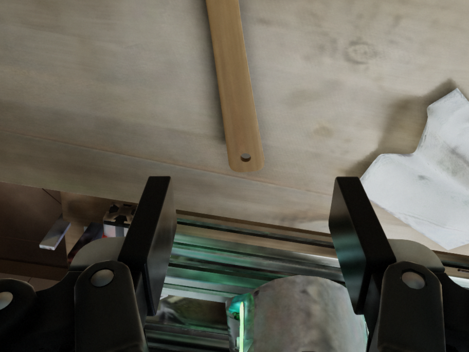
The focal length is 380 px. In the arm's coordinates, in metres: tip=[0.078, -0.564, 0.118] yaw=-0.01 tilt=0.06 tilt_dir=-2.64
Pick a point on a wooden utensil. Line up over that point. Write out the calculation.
Wooden utensil: pixel (222, 1)
Where the gripper would land: (262, 38)
Gap right in the picture: about -0.026 m
Gap up in the picture: about 0.030 m
Picture right, in the arm's axes = (cos(yaw), sin(yaw)) = (cos(-0.01), sin(-0.01)) = (1.000, -0.010)
Picture up, in the arm's axes = (-sin(yaw), cos(yaw)) = (0.010, 1.000)
Move = gap right * picture right + gap up * picture up = -0.026 * (1.000, -0.010) + 0.030 * (0.010, 1.000) = (-0.026, 0.030) m
New position = tip + move = (0.078, -0.564) + (-0.026, 0.030) = (0.052, -0.534) m
Distance to move = sqrt((-0.026)^2 + 0.030^2) = 0.040 m
Lined up before moving (within 0.02 m)? 0.040 >= 0.02, so no
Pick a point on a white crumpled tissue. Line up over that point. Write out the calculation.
White crumpled tissue: pixel (443, 196)
Where the gripper would land: (262, 38)
Gap right in the picture: about 0.163 m
Gap up in the picture: about -0.131 m
Picture right, in the arm's axes = (cos(yaw), sin(yaw)) = (cos(-0.01), sin(-0.01)) = (1.000, -0.010)
Picture up, in the arm's axes = (-sin(yaw), cos(yaw)) = (0.010, 1.000)
Move = gap right * picture right + gap up * picture up = 0.163 * (1.000, -0.010) + (-0.131) * (0.010, 1.000) = (0.162, -0.133) m
New position = tip + move = (0.078, -0.564) + (0.162, -0.133) = (0.240, -0.697) m
Distance to move = sqrt(0.162^2 + (-0.133)^2) = 0.210 m
Lined up before moving (within 0.02 m)? 0.210 >= 0.02, so no
